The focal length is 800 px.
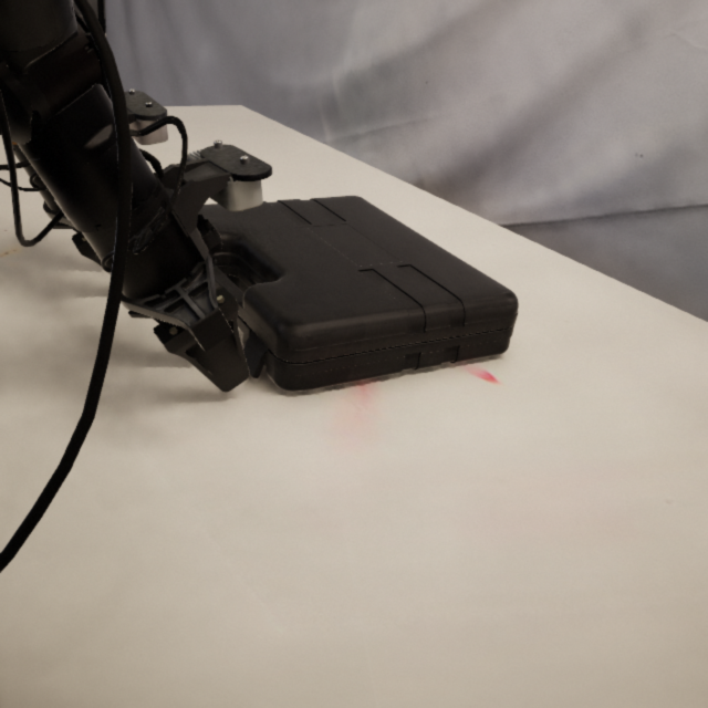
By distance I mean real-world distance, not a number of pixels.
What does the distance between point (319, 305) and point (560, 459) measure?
199 millimetres

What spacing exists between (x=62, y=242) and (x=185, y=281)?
0.34m

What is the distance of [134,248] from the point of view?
1.497 ft

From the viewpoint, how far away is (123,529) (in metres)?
0.43

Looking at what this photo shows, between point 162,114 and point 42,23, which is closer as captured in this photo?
point 42,23

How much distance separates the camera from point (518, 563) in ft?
1.45

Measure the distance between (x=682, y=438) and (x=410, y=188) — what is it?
0.60 meters

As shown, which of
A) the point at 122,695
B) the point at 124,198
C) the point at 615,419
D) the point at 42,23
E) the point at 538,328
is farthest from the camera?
the point at 538,328

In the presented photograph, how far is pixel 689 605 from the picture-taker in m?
0.43

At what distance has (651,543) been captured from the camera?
1.544ft

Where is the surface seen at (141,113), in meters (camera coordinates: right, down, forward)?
(-0.165, -0.186, 0.620)

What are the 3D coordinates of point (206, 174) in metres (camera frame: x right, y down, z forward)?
(-0.093, -0.113, 0.502)

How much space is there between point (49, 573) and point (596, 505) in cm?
31.9

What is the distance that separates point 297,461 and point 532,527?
149 mm

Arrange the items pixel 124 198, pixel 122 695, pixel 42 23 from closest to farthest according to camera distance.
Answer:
pixel 124 198
pixel 122 695
pixel 42 23

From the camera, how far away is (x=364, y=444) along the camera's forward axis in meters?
0.53

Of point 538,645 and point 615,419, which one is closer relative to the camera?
point 538,645

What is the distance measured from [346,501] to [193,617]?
0.402 ft

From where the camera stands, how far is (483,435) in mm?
555

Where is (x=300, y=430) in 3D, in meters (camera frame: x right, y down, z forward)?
(-0.036, 0.051, 0.535)

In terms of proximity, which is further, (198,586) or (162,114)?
(162,114)

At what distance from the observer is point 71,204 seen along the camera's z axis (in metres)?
0.46

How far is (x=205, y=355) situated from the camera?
1.732 feet
